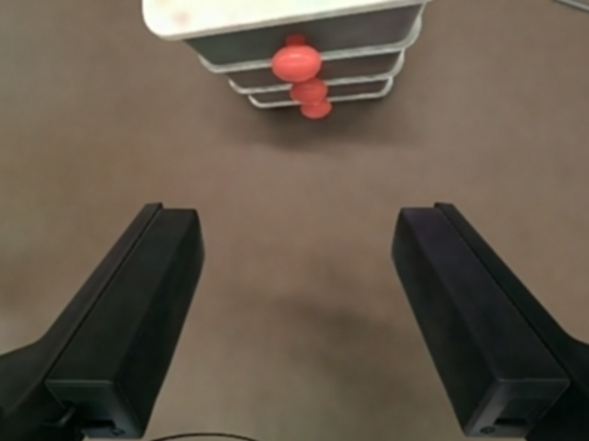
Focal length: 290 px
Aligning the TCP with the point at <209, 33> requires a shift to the left.
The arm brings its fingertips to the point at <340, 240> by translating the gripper 2 inches right, 5 inches down and 5 inches forward.
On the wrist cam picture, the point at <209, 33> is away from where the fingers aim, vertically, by 2 inches up.
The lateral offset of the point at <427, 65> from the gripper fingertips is 5 inches right.
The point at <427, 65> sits 10 inches from the camera.
